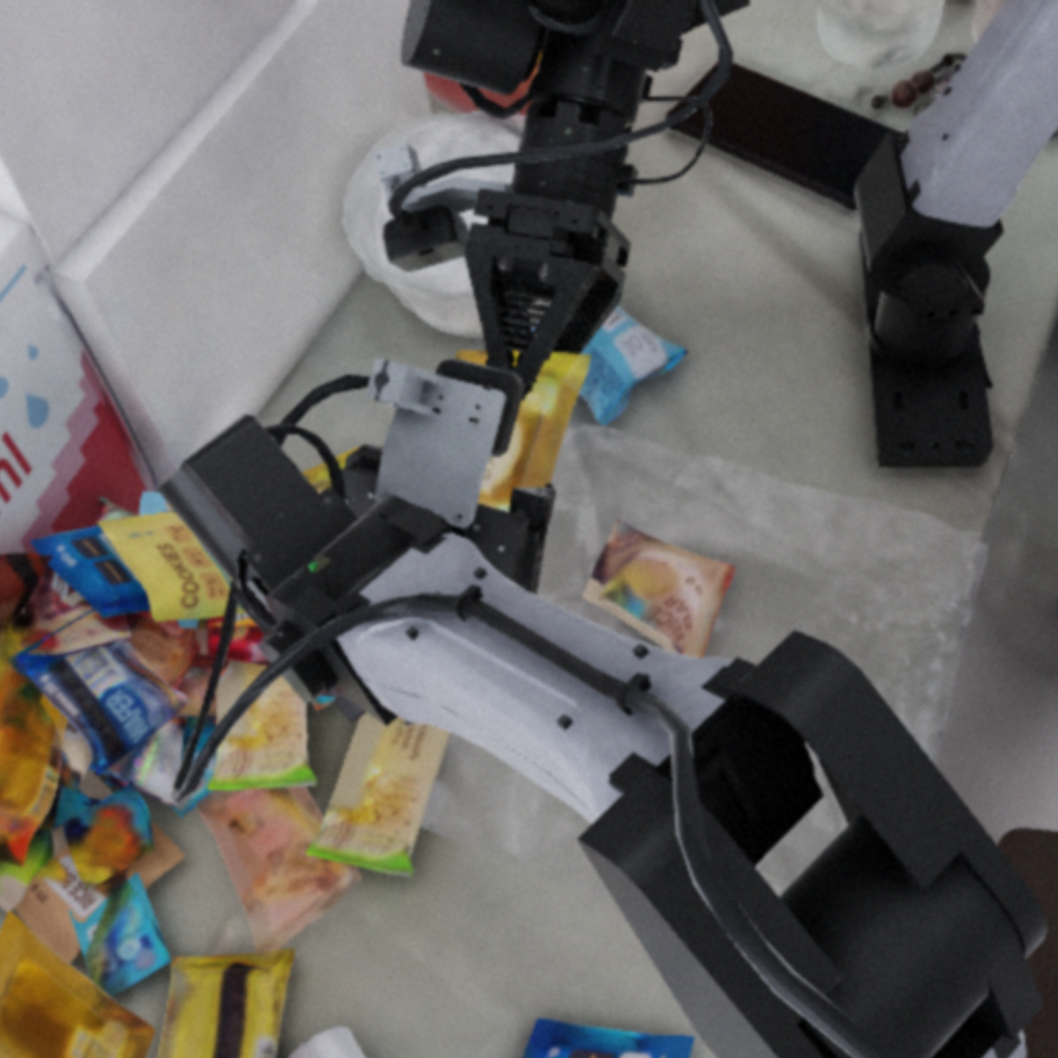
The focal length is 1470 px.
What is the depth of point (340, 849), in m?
0.843
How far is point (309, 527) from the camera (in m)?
0.639
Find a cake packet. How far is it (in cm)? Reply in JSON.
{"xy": [38, 1009], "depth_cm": 80.6}
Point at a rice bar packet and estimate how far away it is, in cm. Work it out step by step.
Pixel: (651, 600)
Edges: (595, 565), (718, 614)
Size in pixels = √((718 − 595)² + (614 − 565)²) = 132 px
Physical size ≈ 8.1 cm
Depth = focal length × physical size / size in pixels = 1470 × 8.1 / 132 = 90.2 cm
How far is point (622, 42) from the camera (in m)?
0.719
